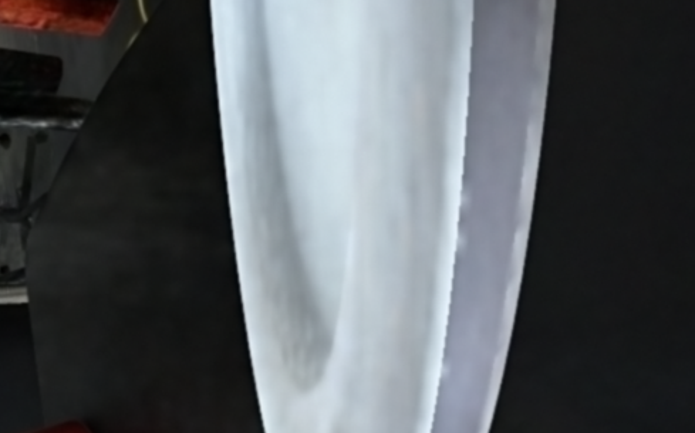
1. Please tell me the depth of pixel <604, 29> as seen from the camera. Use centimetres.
About 12.3 cm.
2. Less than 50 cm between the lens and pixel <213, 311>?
Yes.
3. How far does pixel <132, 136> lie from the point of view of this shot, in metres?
About 0.285 m.
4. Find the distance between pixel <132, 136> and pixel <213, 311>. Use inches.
About 3.4 in.
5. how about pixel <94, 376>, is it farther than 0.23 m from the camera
Yes.
